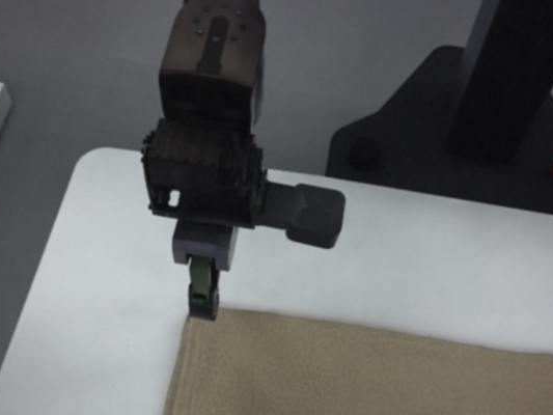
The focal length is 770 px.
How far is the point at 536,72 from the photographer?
1393 mm

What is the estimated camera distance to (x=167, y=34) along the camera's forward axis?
86.66 inches

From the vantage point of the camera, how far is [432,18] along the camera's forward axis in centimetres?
227.9

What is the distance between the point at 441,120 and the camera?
1.688 metres

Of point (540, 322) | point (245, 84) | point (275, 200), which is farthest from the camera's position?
point (540, 322)

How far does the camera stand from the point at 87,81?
2.104 meters

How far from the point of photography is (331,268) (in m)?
0.987

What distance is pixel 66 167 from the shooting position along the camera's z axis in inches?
77.30

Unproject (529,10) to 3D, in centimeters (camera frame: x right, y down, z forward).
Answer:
(41.7, -32.4, 128.0)

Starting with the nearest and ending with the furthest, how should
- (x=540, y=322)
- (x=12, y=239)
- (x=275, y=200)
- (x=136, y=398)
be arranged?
1. (x=275, y=200)
2. (x=136, y=398)
3. (x=540, y=322)
4. (x=12, y=239)

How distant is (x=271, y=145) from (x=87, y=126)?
0.486m

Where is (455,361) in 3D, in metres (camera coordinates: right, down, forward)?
(0.212, 0.182, 0.919)

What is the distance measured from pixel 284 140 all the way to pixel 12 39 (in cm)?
82.7

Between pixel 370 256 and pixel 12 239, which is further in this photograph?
pixel 12 239

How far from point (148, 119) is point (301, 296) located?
1196 millimetres

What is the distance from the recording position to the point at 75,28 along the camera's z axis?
2197 mm

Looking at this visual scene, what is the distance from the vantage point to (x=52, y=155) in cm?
198.0

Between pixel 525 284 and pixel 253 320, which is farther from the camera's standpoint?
pixel 525 284

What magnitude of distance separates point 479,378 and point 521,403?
5.3 cm

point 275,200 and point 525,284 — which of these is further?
point 525,284

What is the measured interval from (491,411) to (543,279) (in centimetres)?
19.7

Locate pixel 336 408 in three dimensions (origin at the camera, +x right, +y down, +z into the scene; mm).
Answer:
(69, 229, 884)

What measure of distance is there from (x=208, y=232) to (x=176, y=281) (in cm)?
25.7
